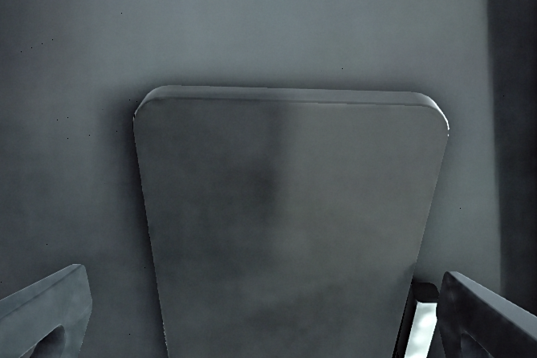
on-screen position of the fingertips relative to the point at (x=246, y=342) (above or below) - Above.
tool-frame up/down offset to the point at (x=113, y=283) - Down 2.2 centimetres.
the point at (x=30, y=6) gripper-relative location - Left 5.3 centimetres, up 6.5 centimetres, forward 1.9 centimetres.
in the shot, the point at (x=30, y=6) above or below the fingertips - Above.
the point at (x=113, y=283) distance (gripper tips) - 6.1 centimetres.
